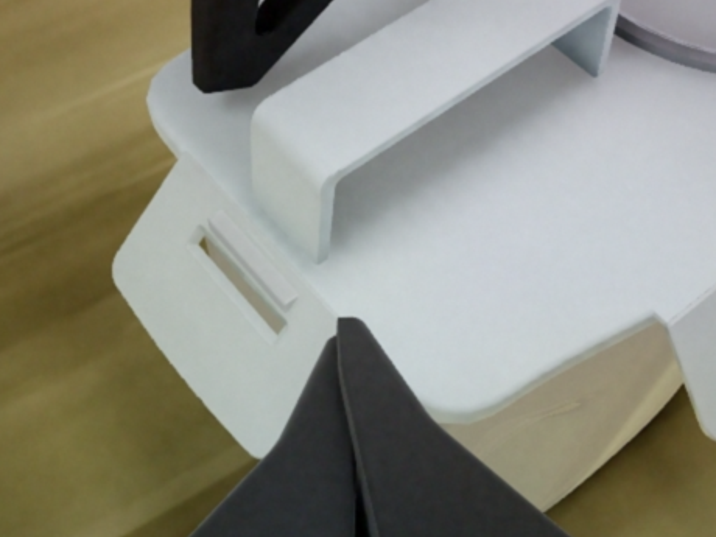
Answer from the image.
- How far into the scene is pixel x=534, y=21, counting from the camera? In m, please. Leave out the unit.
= 0.174
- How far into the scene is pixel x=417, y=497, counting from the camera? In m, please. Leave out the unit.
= 0.078
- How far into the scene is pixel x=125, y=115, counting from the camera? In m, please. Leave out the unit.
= 0.395
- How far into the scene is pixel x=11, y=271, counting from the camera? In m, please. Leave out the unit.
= 0.356
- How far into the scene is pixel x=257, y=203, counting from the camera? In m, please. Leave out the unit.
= 0.181
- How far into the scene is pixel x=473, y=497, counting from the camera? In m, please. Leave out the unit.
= 0.078
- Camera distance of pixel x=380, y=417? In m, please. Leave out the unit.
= 0.093
